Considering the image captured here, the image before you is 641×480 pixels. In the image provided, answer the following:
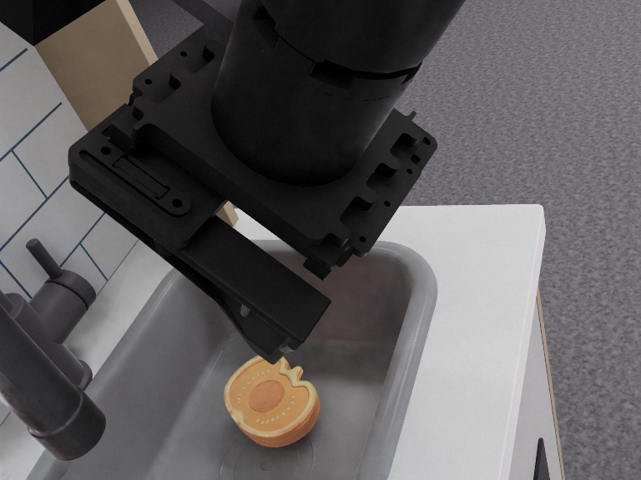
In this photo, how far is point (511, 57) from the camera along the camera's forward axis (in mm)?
1777

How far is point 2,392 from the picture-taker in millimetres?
215

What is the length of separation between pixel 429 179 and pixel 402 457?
1.244m

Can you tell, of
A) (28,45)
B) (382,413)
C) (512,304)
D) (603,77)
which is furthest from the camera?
(603,77)

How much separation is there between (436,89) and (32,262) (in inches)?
59.99

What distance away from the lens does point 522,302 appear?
1.058 feet

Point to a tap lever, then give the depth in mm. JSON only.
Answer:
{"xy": [67, 281], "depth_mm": 369}

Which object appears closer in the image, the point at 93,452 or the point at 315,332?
the point at 93,452

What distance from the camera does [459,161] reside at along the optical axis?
1500 mm

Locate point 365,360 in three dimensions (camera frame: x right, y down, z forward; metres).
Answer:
(0.029, 0.076, 0.408)

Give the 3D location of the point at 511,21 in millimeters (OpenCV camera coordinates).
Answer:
(566, -651, 1931)

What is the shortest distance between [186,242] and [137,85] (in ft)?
0.189

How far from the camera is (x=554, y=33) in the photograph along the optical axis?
70.79 inches

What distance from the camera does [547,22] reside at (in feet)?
6.103

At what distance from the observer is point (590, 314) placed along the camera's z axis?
3.539 feet

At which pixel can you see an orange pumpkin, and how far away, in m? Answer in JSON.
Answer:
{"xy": [262, 413], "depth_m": 0.364}

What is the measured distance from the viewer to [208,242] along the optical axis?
0.734 ft

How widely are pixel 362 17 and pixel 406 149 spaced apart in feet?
0.327

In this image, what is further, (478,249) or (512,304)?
(478,249)
